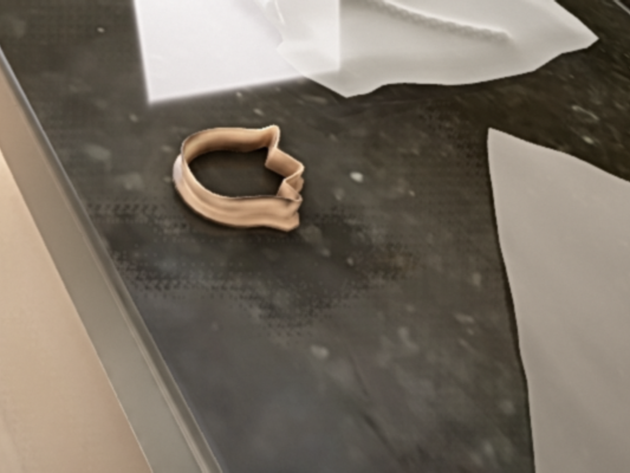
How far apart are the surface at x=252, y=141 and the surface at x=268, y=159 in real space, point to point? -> 0.4 inches
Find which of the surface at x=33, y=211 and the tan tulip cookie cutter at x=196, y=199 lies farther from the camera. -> the surface at x=33, y=211
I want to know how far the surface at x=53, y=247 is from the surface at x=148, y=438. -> 3.9 inches
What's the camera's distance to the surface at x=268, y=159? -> 9.1 inches
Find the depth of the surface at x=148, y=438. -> 8.3 inches
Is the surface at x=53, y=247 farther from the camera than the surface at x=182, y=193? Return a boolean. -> true
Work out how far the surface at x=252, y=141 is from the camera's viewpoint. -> 9.1 inches
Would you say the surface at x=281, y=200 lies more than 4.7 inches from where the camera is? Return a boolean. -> true
